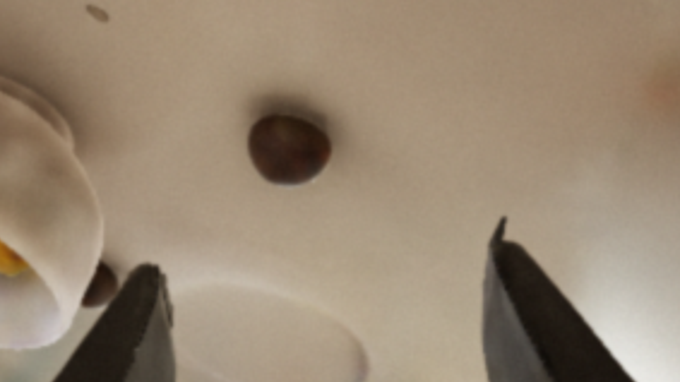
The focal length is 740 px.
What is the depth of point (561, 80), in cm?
21.5
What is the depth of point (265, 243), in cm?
31.5
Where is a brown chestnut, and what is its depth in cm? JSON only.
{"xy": [289, 138], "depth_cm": 24.0}
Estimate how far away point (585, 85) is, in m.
0.214
